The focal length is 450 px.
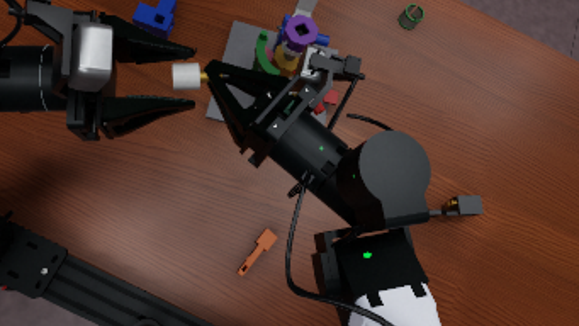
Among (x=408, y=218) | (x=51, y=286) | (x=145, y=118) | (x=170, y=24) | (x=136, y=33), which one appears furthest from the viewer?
(x=170, y=24)

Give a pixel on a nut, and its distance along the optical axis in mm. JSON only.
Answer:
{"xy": [306, 39], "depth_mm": 559}

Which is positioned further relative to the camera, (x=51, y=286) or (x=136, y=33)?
(x=51, y=286)

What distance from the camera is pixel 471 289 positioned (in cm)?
77.3

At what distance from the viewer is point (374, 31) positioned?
2.779ft

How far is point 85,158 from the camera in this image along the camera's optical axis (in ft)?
2.253

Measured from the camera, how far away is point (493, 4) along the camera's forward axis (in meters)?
1.867

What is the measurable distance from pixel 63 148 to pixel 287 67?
36.8cm

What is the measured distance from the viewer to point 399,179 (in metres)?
0.335

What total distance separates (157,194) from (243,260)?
0.168m

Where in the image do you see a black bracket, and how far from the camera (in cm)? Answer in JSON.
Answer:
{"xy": [466, 204], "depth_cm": 74.5}

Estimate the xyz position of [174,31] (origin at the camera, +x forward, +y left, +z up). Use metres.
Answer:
(0.761, 0.204, 0.234)

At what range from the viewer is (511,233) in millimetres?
812

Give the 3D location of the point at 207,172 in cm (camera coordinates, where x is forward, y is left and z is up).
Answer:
(72.2, 13.2, -1.2)

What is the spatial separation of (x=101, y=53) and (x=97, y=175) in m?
0.431

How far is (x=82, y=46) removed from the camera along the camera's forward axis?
0.959 feet

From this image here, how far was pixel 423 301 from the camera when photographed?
369 millimetres

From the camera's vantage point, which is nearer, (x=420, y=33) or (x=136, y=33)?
(x=136, y=33)

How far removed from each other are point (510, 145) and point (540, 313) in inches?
11.38
